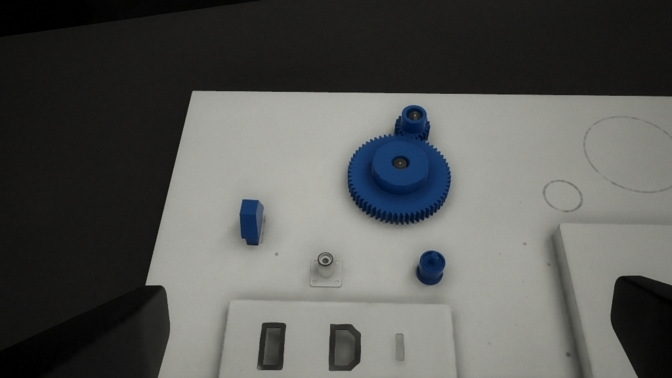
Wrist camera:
Operator: What's the straight distance from the small blue block at pixel x=255, y=221 over to the small blue cylinder at pixel x=428, y=274 in centimeters? Tell me briefly.
Robot: Roughly 9.8 cm in a straight line.
Operator: For the log: distance between the small blue gear at pixel x=405, y=125 and the large blue toothed wheel at pixel x=379, y=179 in centimeters? Tell me briefly.
Robot: About 4.7 cm, straight-line.
Operator: If you measured straight from the surface at x=167, y=331 to the surface at x=121, y=297 with a ruler, what would you get in centimeters? Tell me briefly.
Robot: Just about 1.4 cm.
Operator: Is the small blue cylinder at pixel x=428, y=274 further away from the camera than the small blue gear at pixel x=405, y=125? Return a boolean.
Robot: false
Operator: 60 cm — is the surface at x=525, y=60 closer than that to the camera? Return a boolean.
Robot: true
Operator: depth of the small blue block at pixel x=255, y=221
Report lengths in centimeters. Tell me briefly.
Robot: Close to 31.1 cm.
Operator: The surface at x=525, y=60 to the surface at x=493, y=317, how far in centimeters? Tell me briefly.
Robot: About 21.4 cm, straight-line.
Operator: Estimate the camera's range to the large blue toothed wheel at pixel x=379, y=179. Report lengths in centimeters. Tell me briefly.
Robot: Depth: 33.1 cm.
